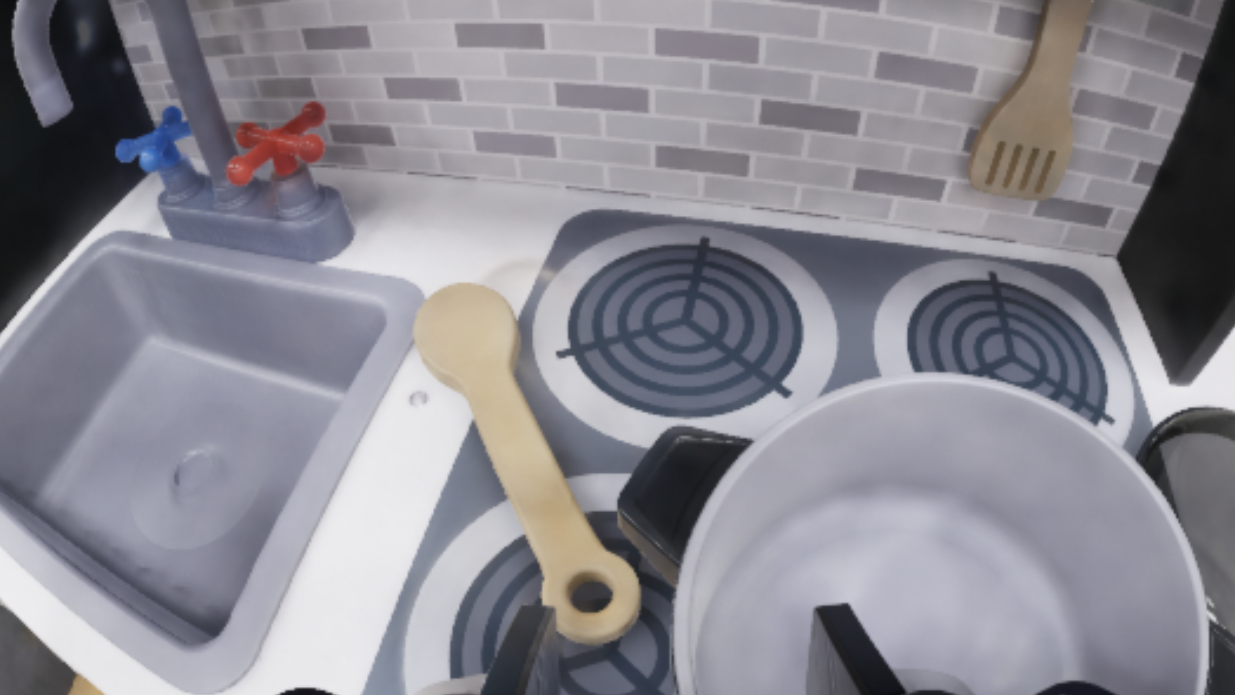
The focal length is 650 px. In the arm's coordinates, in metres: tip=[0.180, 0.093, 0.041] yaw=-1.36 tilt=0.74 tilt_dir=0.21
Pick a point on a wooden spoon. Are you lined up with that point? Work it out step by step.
Wooden spoon: at (562, 540)
Spot straight below the gripper: (681, 685)
Offset right in the image ≈ -0.033 m
Offset up in the image ≈ 0.041 m
Image right, in the arm's axes = (cos(yaw), sin(yaw)) = (cos(-1.36), sin(-1.36)) = (0.209, -0.978)
Image up, in the arm's axes = (-sin(yaw), cos(yaw)) = (0.978, 0.209)
Move = offset right · image right + offset up · image up = -0.033 · (0.209, -0.978) + 0.041 · (0.978, 0.209) = (0.033, 0.041) m
Goal = tip + move = (0.180, 0.093) + (0.033, 0.041) = (0.213, 0.134) m
Distance to move = √(0.033² + 0.041²) = 0.053 m
Lined up (within 0.02 m)? 0.053 ≥ 0.02, so no
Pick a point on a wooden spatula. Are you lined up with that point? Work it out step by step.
Wooden spatula: at (1009, 137)
Spot straight below the gripper: (681, 685)
Offset right in the image ≈ 0.139 m
Offset up in the image ≈ 0.181 m
Image right, in the arm's axes = (cos(yaw), sin(yaw)) = (cos(-1.36), sin(-1.36)) = (0.209, -0.978)
Image up, in the arm's axes = (-sin(yaw), cos(yaw)) = (0.978, 0.209)
Move = offset right · image right + offset up · image up = 0.139 · (0.209, -0.978) + 0.181 · (0.978, 0.209) = (0.206, -0.098) m
Goal = tip + move = (0.180, 0.093) + (0.206, -0.098) = (0.386, -0.005) m
Distance to move = √(0.206² + (-0.098)²) = 0.228 m
Lined up (within 0.02 m)? 0.228 ≥ 0.02, so no
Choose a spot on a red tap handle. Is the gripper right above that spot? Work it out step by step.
Red tap handle: at (288, 149)
Spot straight below the gripper: (681, 685)
Offset right in the image ≈ -0.164 m
Offset up in the image ≈ 0.178 m
Image right, in the arm's axes = (cos(yaw), sin(yaw)) = (cos(-1.36), sin(-1.36)) = (0.209, -0.978)
Image up, in the arm's axes = (-sin(yaw), cos(yaw)) = (0.978, 0.209)
Move = offset right · image right + offset up · image up = -0.164 · (0.209, -0.978) + 0.178 · (0.978, 0.209) = (0.140, 0.198) m
Goal = tip + move = (0.180, 0.093) + (0.140, 0.198) = (0.320, 0.291) m
Distance to move = √(0.140² + 0.198²) = 0.242 m
Lined up (within 0.02 m)? 0.242 ≥ 0.02, so no
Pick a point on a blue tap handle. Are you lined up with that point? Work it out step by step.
Blue tap handle: at (154, 151)
Spot straight below the gripper: (681, 685)
Offset right in the image ≈ -0.250 m
Offset up in the image ≈ 0.181 m
Image right, in the arm's axes = (cos(yaw), sin(yaw)) = (cos(-1.36), sin(-1.36)) = (0.209, -0.978)
Image up, in the arm's axes = (-sin(yaw), cos(yaw)) = (0.978, 0.209)
Move = offset right · image right + offset up · image up = -0.250 · (0.209, -0.978) + 0.181 · (0.978, 0.209) = (0.125, 0.282) m
Goal = tip + move = (0.180, 0.093) + (0.125, 0.282) = (0.305, 0.375) m
Distance to move = √(0.125² + 0.282²) = 0.308 m
Lined up (within 0.02 m)? 0.308 ≥ 0.02, so no
